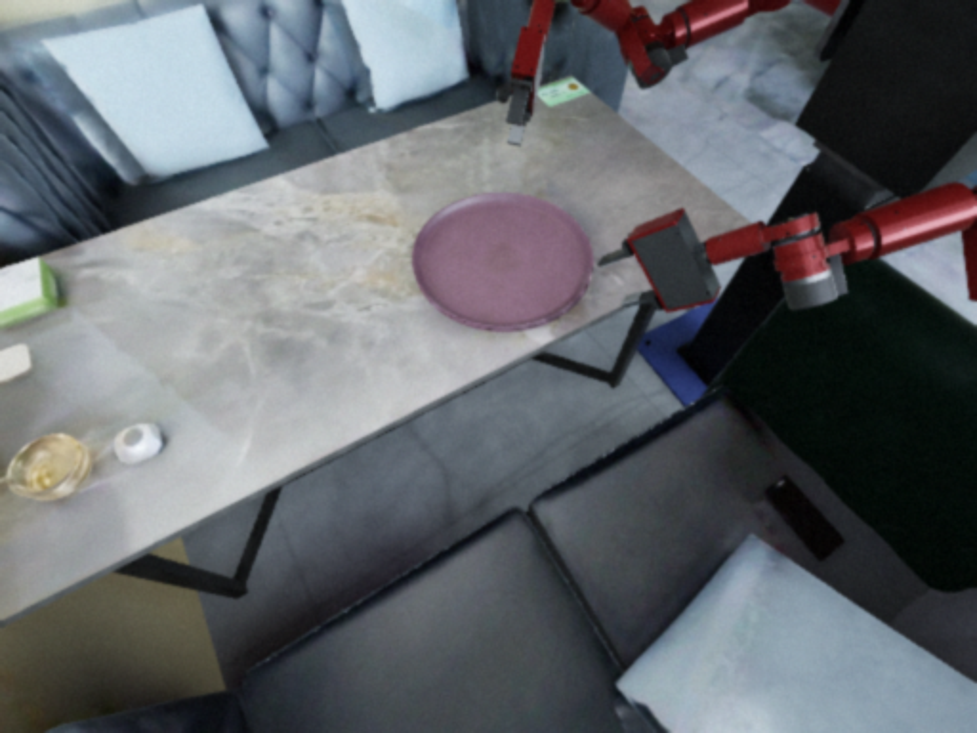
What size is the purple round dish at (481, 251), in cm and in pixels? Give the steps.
Real size ≈ 35.2 cm
Opposite edges: (412, 260), (593, 260)
Size in the image = 593 − 412 = 181 px
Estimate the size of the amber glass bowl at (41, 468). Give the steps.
Real size ≈ 10.3 cm
Opposite edges: (26, 445), (73, 492)
Size in the image = √((73 − 26)² + (492 − 445)²) = 66 px
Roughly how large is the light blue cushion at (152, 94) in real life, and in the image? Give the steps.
Real size ≈ 37.9 cm
Opposite edges: (103, 118), (226, 60)
Size in the image = √((226 − 103)² + (118 − 60)²) = 136 px
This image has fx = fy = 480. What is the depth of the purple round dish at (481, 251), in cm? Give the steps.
Distance from the camera = focal length × real size ÷ size in the image = 480 × 35.2 ÷ 181 = 93.3 cm
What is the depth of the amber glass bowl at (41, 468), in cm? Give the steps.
Distance from the camera = focal length × real size ÷ size in the image = 480 × 10.3 ÷ 66 = 74.9 cm
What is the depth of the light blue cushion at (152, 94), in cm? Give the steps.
Distance from the camera = focal length × real size ÷ size in the image = 480 × 37.9 ÷ 136 = 133.8 cm
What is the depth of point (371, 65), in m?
1.610
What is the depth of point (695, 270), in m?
0.741
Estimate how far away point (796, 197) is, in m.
1.097
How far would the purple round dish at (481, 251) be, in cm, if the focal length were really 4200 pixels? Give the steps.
Distance from the camera = focal length × real size ÷ size in the image = 4200 × 35.2 ÷ 181 = 816.8 cm
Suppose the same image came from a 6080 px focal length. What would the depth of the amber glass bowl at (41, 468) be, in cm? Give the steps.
Distance from the camera = focal length × real size ÷ size in the image = 6080 × 10.3 ÷ 66 = 948.8 cm
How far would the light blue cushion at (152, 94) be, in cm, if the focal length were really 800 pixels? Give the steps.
Distance from the camera = focal length × real size ÷ size in the image = 800 × 37.9 ÷ 136 = 222.9 cm
